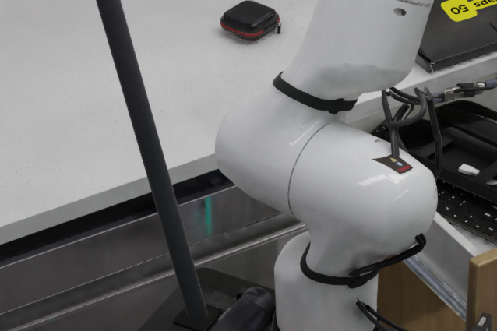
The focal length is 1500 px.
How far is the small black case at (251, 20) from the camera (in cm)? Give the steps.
True size ≈ 8.2 cm
Edge pixels: (223, 29), (276, 13)
Size in pixels = √((276 − 223)² + (29 − 13)²) = 55 px
Distance = focal length × true size / size in pixels = 1500 × 8.2 / 55 = 223.6 cm
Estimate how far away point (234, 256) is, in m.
2.097
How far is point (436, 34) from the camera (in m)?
2.157
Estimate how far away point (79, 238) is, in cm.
194.4
